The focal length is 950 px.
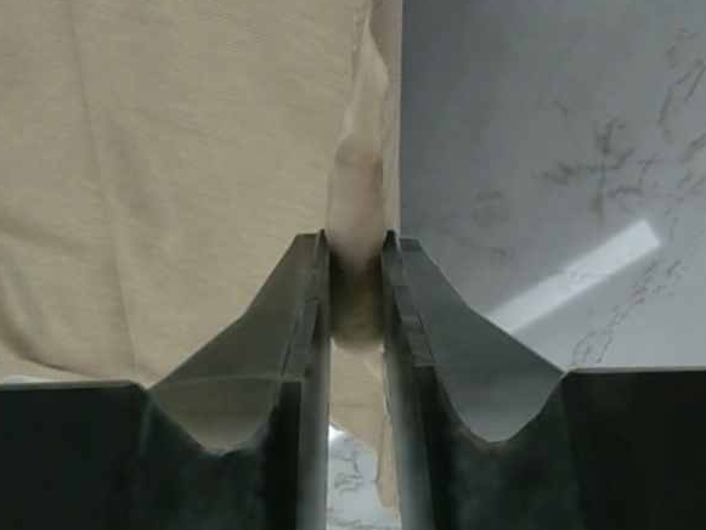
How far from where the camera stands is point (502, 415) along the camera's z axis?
7.5 centimetres

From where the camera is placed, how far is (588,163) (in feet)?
0.97

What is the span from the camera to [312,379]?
104 millimetres

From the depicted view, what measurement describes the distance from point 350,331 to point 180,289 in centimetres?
16.3

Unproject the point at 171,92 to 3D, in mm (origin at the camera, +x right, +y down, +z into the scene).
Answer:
(-50, -46, 267)

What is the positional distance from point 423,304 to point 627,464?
79 mm

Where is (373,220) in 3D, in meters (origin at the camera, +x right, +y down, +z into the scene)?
(0.003, -0.006, 0.142)

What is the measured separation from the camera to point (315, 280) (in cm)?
12.3

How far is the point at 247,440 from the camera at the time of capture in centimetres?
6.8

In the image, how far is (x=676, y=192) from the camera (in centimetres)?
29.9

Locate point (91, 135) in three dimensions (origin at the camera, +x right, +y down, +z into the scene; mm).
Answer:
(-77, -37, 285)

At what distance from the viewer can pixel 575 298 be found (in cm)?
31.7

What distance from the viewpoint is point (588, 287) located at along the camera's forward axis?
0.32 meters

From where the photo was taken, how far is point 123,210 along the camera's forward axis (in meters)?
0.29
